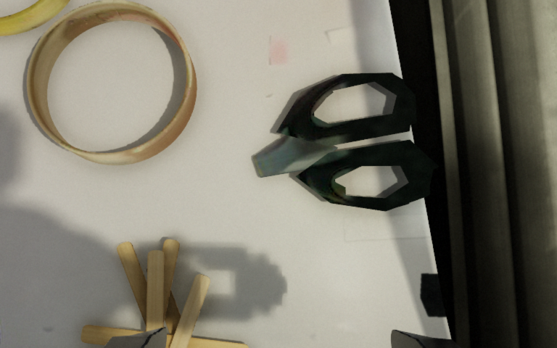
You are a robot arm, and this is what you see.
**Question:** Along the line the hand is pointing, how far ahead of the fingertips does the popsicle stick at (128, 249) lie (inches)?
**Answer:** 4 inches

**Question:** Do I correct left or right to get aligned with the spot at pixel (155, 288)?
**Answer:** Left

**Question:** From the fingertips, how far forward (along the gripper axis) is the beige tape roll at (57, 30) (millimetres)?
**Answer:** 100 millimetres

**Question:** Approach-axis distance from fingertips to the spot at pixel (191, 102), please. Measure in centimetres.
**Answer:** 10 centimetres

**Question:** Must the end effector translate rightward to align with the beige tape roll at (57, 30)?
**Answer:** No

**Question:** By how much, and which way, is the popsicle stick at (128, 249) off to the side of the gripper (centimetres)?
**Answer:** Left by 8 centimetres

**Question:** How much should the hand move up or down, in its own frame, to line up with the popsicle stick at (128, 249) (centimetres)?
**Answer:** Up by 2 centimetres

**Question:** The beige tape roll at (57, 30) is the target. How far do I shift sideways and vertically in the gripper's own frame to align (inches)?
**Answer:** Left by 5 inches, up by 6 inches

